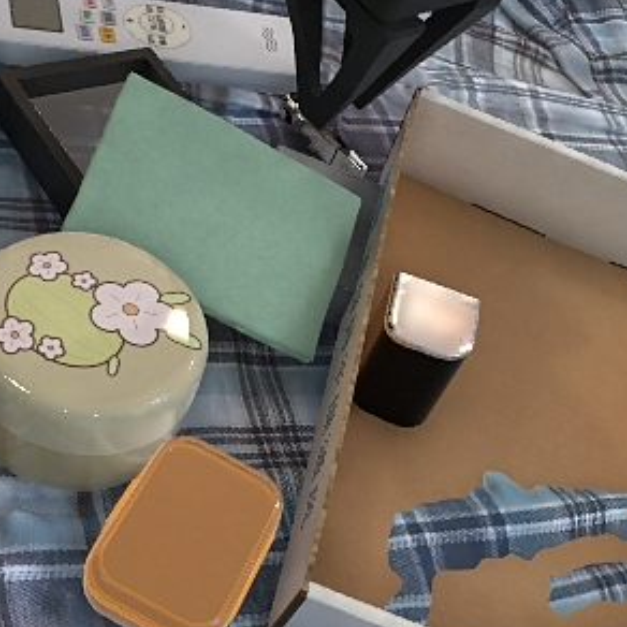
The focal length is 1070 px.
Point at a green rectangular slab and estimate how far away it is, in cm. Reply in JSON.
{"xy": [241, 239], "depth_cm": 37.7}
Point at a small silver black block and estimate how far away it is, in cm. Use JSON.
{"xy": [404, 381], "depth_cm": 36.7}
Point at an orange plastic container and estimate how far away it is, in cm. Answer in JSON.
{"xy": [211, 552], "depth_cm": 31.6}
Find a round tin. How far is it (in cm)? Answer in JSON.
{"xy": [16, 449], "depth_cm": 32.0}
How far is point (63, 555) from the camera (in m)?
0.321
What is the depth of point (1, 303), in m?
0.314
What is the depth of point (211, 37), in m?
0.468
